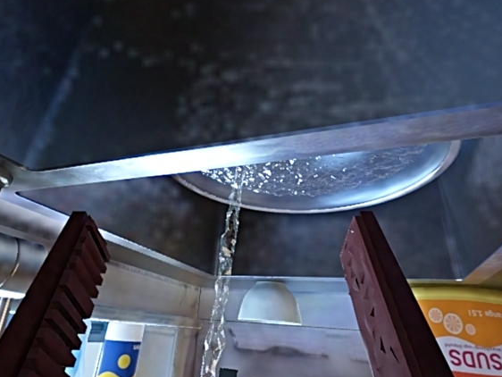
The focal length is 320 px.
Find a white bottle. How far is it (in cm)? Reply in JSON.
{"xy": [119, 356], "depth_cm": 55.6}
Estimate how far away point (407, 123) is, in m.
0.14
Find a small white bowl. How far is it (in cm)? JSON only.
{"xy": [270, 296], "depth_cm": 53.9}
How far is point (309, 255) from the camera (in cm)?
52.8
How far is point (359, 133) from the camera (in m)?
0.15
